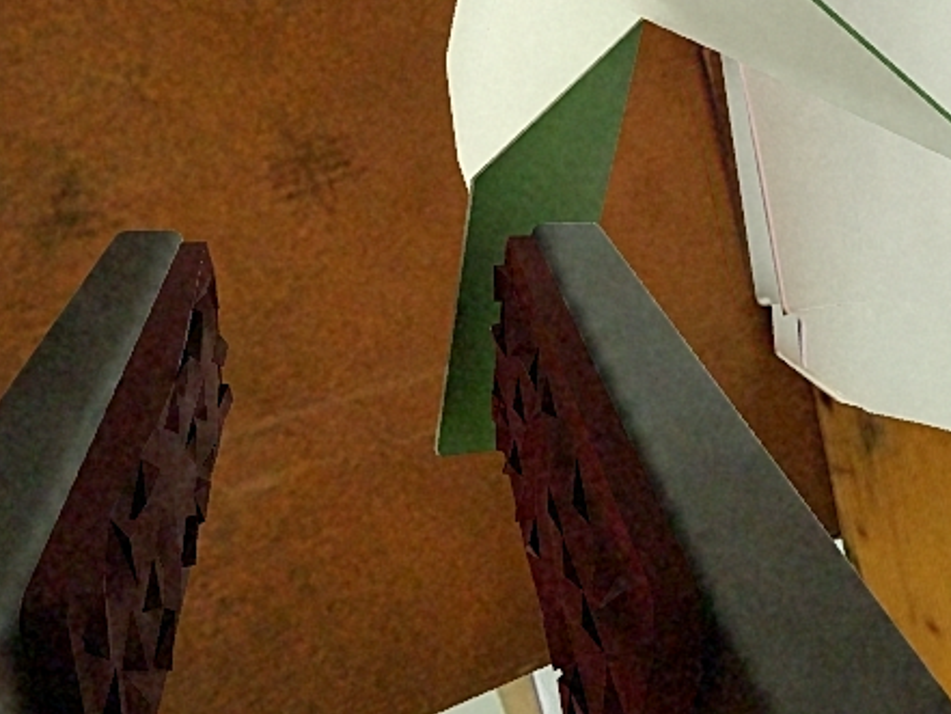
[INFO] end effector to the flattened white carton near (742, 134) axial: 309 mm
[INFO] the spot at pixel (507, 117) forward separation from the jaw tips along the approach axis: 88 mm
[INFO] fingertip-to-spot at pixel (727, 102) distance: 359 mm
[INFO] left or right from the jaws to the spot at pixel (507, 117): right
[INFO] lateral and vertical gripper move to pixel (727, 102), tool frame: right by 158 mm, then down by 58 mm
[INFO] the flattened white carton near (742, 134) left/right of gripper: right
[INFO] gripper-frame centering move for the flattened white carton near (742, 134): right by 163 mm, then down by 70 mm
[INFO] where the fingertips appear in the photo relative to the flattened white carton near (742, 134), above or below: below
